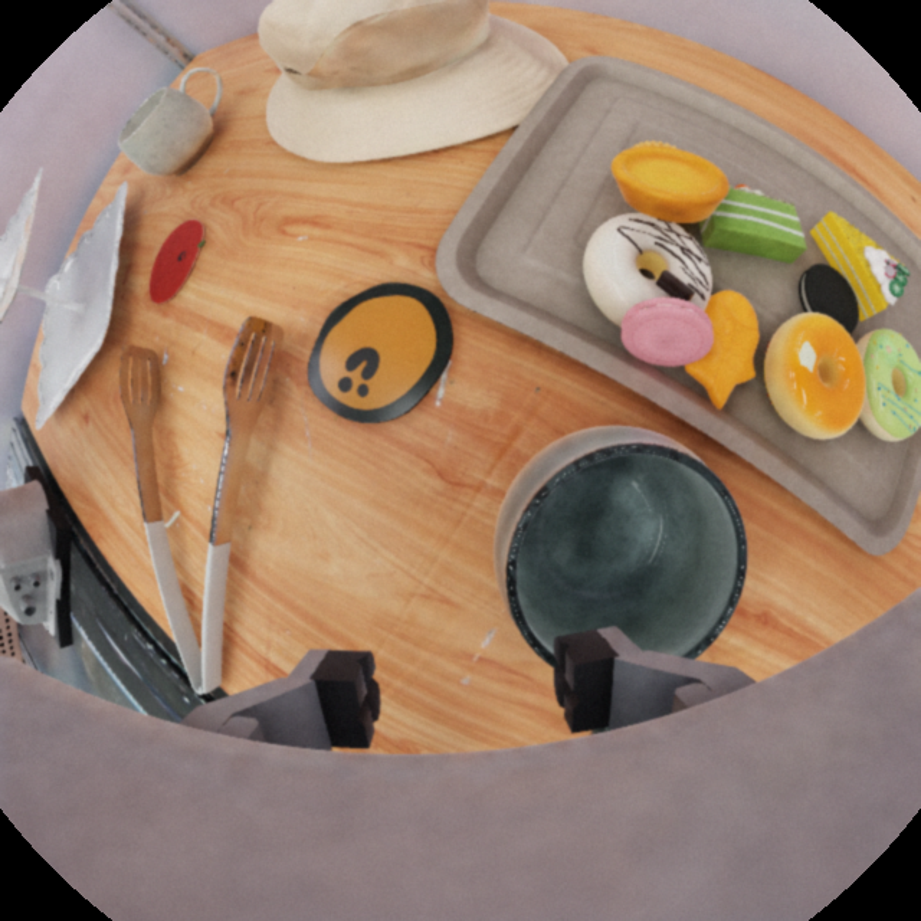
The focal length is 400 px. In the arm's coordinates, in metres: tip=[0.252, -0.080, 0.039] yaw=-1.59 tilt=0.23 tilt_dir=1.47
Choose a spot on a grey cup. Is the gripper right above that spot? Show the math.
Grey cup: pixel (665, 540)
Going straight down, the gripper lands at: (499, 590)
Offset right in the picture: about 0.079 m
Offset up in the picture: about 0.004 m
Picture right, in the arm's axes = (cos(yaw), sin(yaw)) = (cos(-1.59), sin(-1.59)) = (-0.019, -1.000)
Picture up, in the arm's axes = (-sin(yaw), cos(yaw)) = (1.000, -0.019)
Move = offset right * picture right + offset up * picture up = 0.079 * (-0.019, -1.000) + 0.004 * (1.000, -0.019) = (0.002, -0.079) m
Goal = tip + move = (0.252, -0.080) + (0.002, -0.079) = (0.254, -0.159) m
Length of the move = sqrt(0.002^2 + (-0.079)^2) = 0.079 m
Lined up (within 0.02 m)? 0.079 >= 0.02, so no
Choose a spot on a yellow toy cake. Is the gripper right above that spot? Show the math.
Yellow toy cake: pixel (858, 248)
Going straight down, the gripper lands at: (499, 590)
Offset right in the picture: about 0.240 m
Offset up in the picture: about 0.160 m
Picture right, in the arm's axes = (cos(yaw), sin(yaw)) = (cos(-1.59), sin(-1.59)) = (-0.019, -1.000)
Picture up, in the arm's axes = (-sin(yaw), cos(yaw)) = (1.000, -0.019)
Move = offset right * picture right + offset up * picture up = 0.240 * (-0.019, -1.000) + 0.160 * (1.000, -0.019) = (0.155, -0.243) m
Goal = tip + move = (0.252, -0.080) + (0.155, -0.243) = (0.407, -0.323) m
Length of the move = sqrt(0.155^2 + (-0.243)^2) = 0.288 m
Lined up (within 0.02 m)? 0.288 >= 0.02, so no
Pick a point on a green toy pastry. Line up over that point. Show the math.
Green toy pastry: pixel (750, 228)
Going straight down, the gripper lands at: (499, 590)
Offset right in the picture: about 0.155 m
Offset up in the picture: about 0.166 m
Picture right, in the arm's axes = (cos(yaw), sin(yaw)) = (cos(-1.59), sin(-1.59)) = (-0.019, -1.000)
Picture up, in the arm's axes = (-sin(yaw), cos(yaw)) = (1.000, -0.019)
Move = offset right * picture right + offset up * picture up = 0.155 * (-0.019, -1.000) + 0.166 * (1.000, -0.019) = (0.163, -0.158) m
Goal = tip + move = (0.252, -0.080) + (0.163, -0.158) = (0.415, -0.238) m
Length of the move = sqrt(0.163^2 + (-0.158)^2) = 0.227 m
Lined up before moving (within 0.02 m)? 0.227 >= 0.02, so no
